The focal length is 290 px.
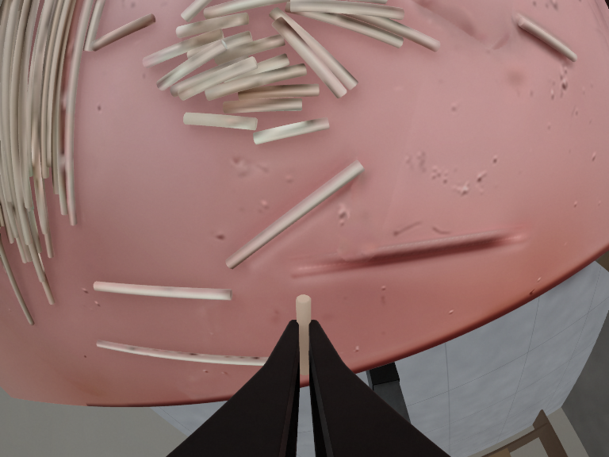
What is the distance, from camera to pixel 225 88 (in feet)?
0.311

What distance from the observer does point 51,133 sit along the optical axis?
9.9 cm

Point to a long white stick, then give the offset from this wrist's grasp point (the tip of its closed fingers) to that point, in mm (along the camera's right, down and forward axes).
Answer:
(138, 350), offset (-111, 43, 56)

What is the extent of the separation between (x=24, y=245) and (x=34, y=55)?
0.110m

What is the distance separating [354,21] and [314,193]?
0.071 m

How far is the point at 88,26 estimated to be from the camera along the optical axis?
81 mm

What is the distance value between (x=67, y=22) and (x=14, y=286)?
0.185 metres

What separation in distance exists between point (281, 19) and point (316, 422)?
0.137 metres

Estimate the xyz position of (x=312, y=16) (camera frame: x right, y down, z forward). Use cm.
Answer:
(0.3, -7.9, 8.8)

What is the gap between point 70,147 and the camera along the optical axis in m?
0.104

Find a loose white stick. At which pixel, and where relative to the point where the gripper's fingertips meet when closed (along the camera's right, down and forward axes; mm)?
(148, 289), offset (-83, -6, 33)

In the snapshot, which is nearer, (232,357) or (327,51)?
(327,51)

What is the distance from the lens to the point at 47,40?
0.079 meters

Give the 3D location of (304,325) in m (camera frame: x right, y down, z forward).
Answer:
(0.000, 0.034, 0.097)

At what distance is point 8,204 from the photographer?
0.351 ft

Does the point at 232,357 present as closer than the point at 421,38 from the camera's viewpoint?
No

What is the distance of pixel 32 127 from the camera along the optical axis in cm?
9.3

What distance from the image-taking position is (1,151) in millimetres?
93
